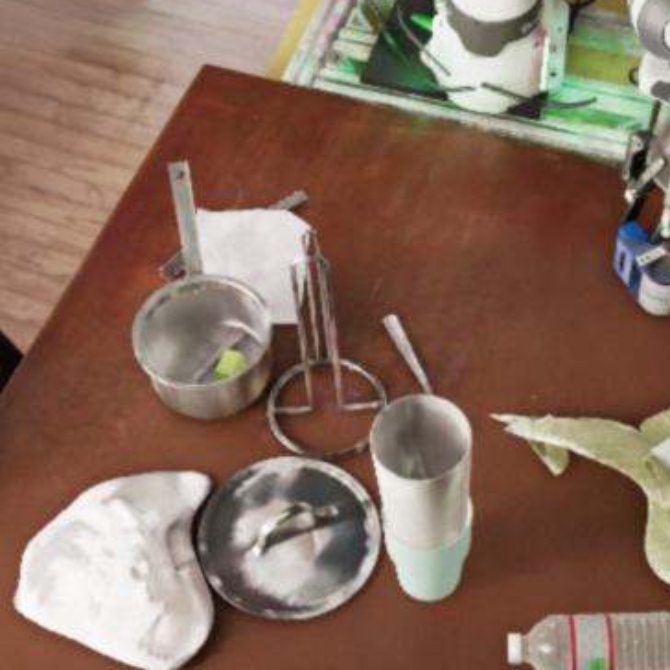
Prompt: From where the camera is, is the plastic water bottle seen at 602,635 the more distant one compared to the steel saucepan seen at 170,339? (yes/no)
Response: No.

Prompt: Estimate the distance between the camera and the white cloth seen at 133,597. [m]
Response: 1.47

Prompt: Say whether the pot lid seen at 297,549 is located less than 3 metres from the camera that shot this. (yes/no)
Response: Yes.

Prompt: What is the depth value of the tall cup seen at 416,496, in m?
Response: 1.29

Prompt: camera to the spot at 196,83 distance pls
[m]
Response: 1.94

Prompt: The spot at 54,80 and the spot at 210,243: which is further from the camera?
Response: spot at 54,80

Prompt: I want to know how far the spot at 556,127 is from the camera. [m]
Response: 1.87

